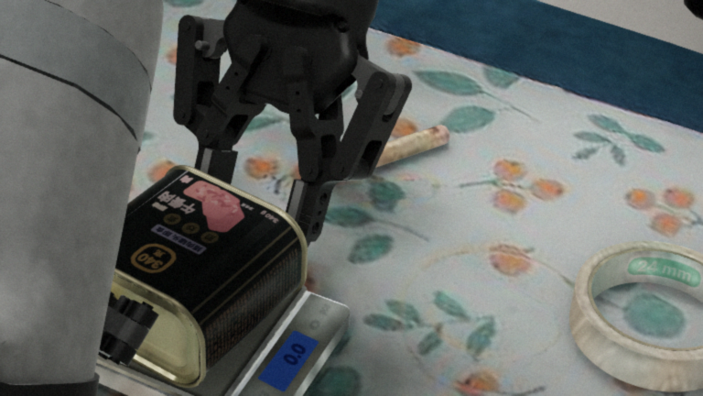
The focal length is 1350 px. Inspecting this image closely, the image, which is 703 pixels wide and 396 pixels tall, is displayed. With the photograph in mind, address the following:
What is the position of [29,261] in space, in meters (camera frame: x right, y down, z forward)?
(-0.078, 0.015, 0.328)

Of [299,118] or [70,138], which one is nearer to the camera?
[70,138]

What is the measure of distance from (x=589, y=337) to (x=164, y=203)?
0.761 feet

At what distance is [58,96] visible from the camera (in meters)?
0.34

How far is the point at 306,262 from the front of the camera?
695 millimetres

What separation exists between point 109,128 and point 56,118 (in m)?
0.02

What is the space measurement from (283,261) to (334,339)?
5.8 centimetres

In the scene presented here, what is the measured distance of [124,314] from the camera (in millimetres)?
552

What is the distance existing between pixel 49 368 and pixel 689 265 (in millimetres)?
494

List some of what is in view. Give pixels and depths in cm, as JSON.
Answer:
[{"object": "beige cylinder", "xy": [406, 148], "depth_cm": 84.0}]

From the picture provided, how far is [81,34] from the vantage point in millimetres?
351

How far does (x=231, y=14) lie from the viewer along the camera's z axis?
0.72 metres

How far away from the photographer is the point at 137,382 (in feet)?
2.20

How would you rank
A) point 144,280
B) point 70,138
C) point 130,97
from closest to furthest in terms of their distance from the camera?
point 70,138 → point 130,97 → point 144,280

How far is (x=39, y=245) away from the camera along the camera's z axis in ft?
1.08

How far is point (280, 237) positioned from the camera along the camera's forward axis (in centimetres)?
67.7

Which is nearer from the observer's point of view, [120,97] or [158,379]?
[120,97]

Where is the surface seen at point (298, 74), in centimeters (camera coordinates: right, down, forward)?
(-2.7, -6.3, 68.7)
